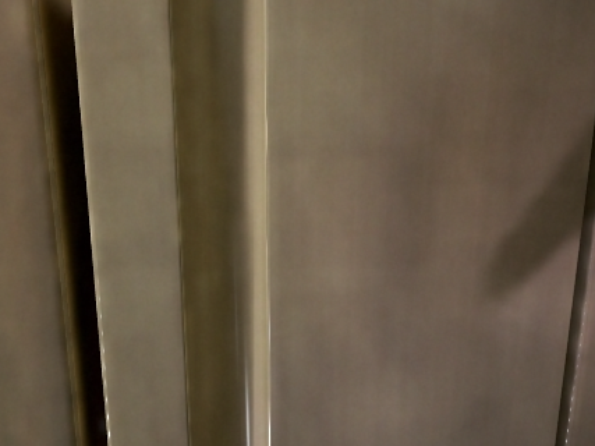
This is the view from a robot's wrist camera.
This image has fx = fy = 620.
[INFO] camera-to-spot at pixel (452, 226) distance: 171mm.
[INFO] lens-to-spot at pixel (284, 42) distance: 143mm.
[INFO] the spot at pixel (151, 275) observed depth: 148mm.
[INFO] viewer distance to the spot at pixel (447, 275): 175mm.
